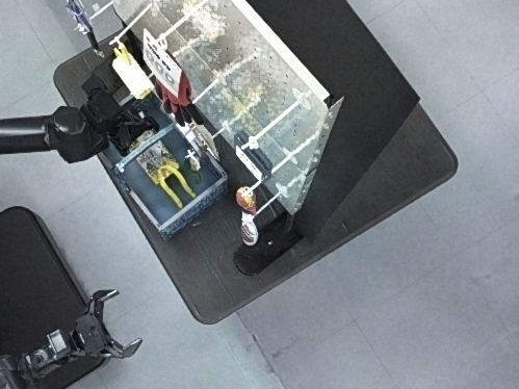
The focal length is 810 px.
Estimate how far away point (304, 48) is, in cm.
114.0
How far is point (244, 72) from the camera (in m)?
1.14
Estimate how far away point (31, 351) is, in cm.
246.5
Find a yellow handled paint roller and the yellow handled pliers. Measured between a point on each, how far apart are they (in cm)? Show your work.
Yellow handled paint roller: pixel (144, 87), depth: about 151.3 cm
Yellow handled pliers: pixel (163, 160), depth: about 191.9 cm
Gap in the image plane: about 12.8 cm
Depth gap = 191.9 - 151.3 = 40.6 cm
Total distance = sqrt(gap in the image plane^2 + depth gap^2) = sqrt(12.8^2 + 40.6^2) = 42.6 cm
